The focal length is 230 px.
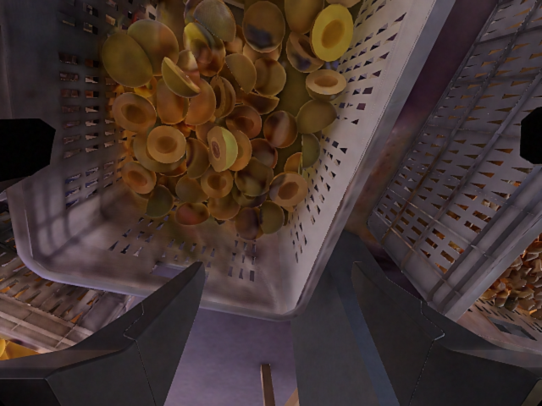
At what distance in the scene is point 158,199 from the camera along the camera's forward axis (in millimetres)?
401

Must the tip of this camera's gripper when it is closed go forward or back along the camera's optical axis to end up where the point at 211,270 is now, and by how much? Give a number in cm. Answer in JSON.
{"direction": "forward", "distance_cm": 23.7}

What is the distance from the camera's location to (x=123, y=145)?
15.50 inches

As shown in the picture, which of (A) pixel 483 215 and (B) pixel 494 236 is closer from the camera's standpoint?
(B) pixel 494 236

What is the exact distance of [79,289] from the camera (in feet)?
1.37

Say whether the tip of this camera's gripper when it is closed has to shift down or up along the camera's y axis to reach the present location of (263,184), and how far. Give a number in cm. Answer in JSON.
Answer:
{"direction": "up", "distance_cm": 6.4}

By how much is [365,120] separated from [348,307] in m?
0.23

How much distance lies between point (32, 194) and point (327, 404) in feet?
1.31

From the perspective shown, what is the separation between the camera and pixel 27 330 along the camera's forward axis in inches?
13.14

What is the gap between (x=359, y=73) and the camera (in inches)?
12.12

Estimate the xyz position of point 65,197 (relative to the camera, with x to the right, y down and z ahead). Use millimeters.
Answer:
(-263, -7, 297)

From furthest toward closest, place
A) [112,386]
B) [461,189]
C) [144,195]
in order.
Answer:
1. [144,195]
2. [461,189]
3. [112,386]

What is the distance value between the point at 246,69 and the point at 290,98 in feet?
0.32

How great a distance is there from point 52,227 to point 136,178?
0.14 meters

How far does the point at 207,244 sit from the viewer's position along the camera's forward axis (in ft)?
1.34

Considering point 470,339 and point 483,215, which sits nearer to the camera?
point 470,339

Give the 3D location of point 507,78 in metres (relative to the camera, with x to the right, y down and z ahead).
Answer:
(0.338, -0.179, 0.332)

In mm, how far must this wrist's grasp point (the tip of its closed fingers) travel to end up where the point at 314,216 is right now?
218

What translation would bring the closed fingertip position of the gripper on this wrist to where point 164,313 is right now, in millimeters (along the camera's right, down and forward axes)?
(-40, 4, -39)

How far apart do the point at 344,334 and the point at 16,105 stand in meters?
0.41

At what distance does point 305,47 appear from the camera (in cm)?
33.6

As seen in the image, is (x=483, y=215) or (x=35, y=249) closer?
(x=35, y=249)

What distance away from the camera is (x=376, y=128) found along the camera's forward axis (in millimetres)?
223

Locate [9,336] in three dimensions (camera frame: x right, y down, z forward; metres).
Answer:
(-0.351, 0.179, 0.312)

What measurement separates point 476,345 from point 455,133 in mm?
441

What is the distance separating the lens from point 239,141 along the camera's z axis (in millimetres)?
353

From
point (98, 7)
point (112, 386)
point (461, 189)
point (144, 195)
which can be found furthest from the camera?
point (144, 195)
